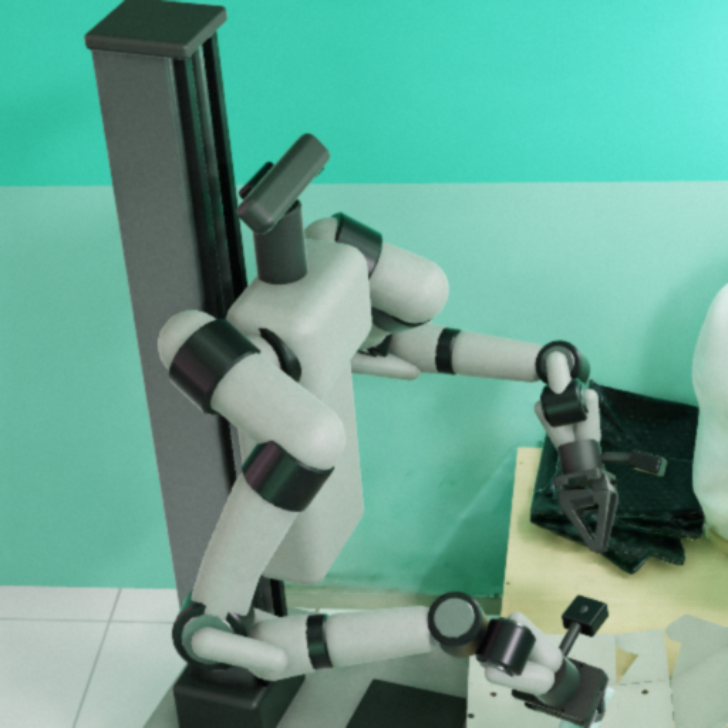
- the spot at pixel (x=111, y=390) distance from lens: 3.2 m
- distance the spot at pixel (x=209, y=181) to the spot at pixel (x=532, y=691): 0.7 m
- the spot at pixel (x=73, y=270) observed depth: 3.1 m
